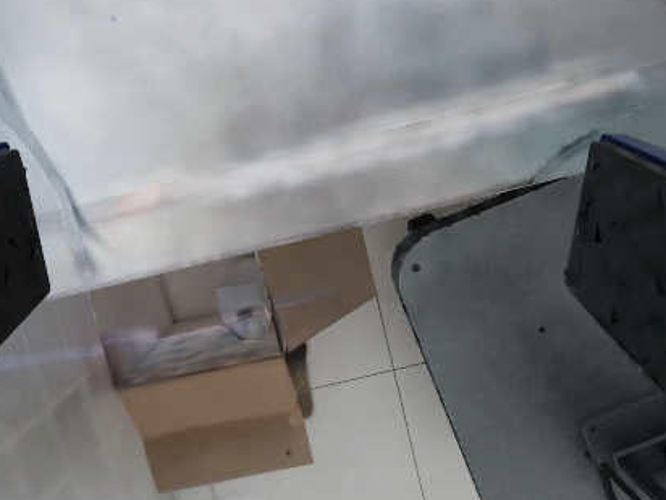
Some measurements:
Tell me how far into the scene the spot at pixel <20, 266> sits, measured from the camera.
82 mm
Tell me how far into the scene the spot at pixel <511, 381> sits, measured from the camera.
807 mm
Tell me how far into the scene the spot at pixel <377, 105> sits, measured from the camera.
218 mm
